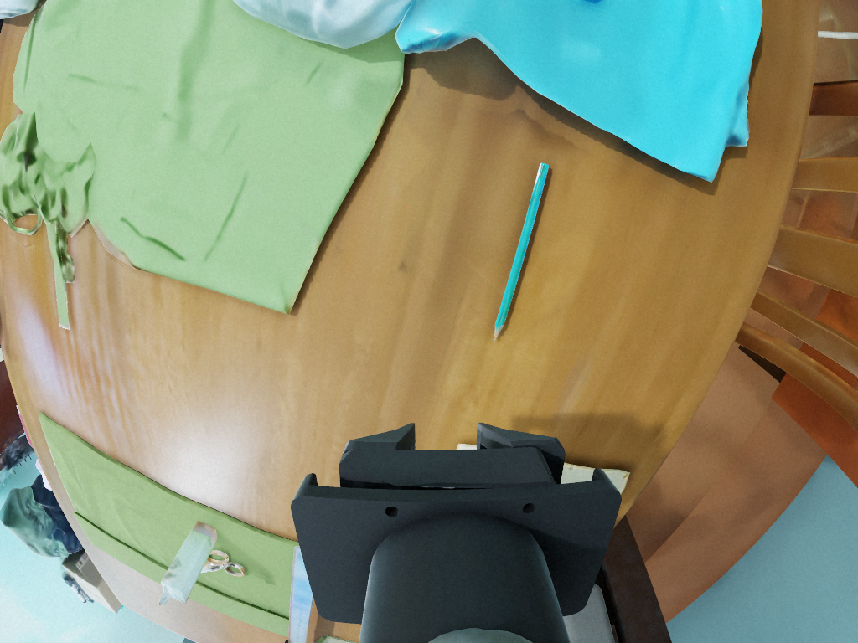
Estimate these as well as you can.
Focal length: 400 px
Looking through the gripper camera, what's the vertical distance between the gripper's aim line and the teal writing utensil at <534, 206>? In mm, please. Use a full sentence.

In the tool frame, the up-or-down offset from the tool line to the teal writing utensil is 127 mm up.

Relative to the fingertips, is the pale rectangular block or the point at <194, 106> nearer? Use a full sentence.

For the pale rectangular block versus the point at <194, 106>, the item nearer the tool tip is the point at <194, 106>.

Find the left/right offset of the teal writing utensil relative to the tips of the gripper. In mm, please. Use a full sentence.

Relative to the jaws, the side-to-side position of the teal writing utensil is 61 mm to the right.

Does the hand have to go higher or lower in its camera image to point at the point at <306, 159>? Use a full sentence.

To point straight at the point at <306, 159>, the robot's hand shifts in its camera picture up.

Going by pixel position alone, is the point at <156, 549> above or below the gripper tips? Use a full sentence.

In the picture, the point at <156, 549> is below the gripper tips.

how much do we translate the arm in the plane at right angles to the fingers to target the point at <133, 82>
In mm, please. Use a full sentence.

In the wrist camera view, aligning the jaws with the point at <133, 82> takes a move of 252 mm to the left and 250 mm up.

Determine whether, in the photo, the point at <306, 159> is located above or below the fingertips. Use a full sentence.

In the photo, the point at <306, 159> is above the fingertips.

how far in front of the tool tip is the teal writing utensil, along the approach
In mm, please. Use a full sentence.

To be level with the teal writing utensil, the gripper must still advance 69 mm.

